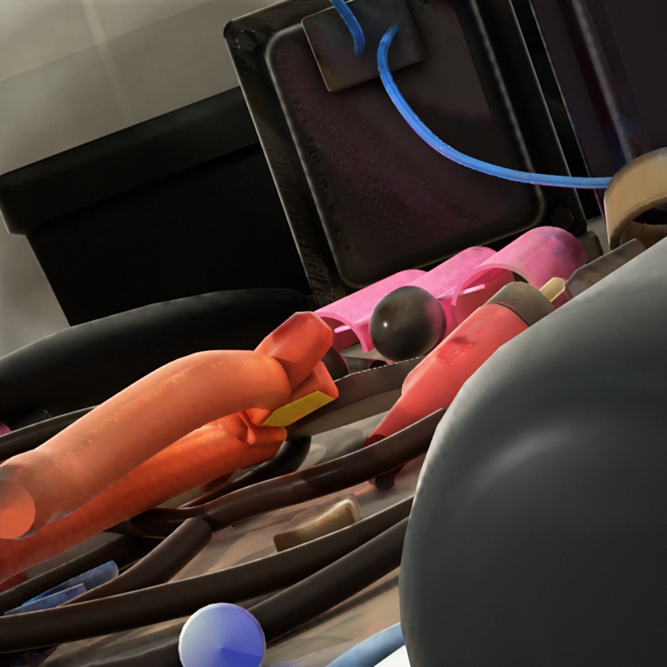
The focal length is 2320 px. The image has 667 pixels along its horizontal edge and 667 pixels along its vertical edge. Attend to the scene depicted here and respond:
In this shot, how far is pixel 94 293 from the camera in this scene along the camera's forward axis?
980 millimetres

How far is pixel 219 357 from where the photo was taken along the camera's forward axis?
1.550ft

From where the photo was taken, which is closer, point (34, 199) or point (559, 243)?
point (559, 243)

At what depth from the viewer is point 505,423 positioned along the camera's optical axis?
0.198 m

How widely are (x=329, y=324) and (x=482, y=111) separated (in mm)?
122

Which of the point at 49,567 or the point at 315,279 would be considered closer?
the point at 49,567

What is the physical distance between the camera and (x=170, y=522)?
19.59 inches

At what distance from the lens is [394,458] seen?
47.3 centimetres

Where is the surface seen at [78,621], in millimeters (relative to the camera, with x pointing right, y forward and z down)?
(-45, 410, 51)

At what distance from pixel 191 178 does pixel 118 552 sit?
0.476 meters

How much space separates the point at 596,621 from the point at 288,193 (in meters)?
0.617

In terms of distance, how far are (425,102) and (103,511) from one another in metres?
0.321

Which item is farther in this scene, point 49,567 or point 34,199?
point 34,199

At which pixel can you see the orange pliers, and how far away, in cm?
[59, 497], 40.6 cm

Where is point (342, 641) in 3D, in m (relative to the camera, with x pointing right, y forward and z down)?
(0.001, 0.360, 0.048)

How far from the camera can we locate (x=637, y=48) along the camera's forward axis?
2.124 ft

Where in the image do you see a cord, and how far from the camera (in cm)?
[299, 605], 37.7 cm

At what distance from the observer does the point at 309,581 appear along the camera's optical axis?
1.246ft

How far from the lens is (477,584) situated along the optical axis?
0.200 meters
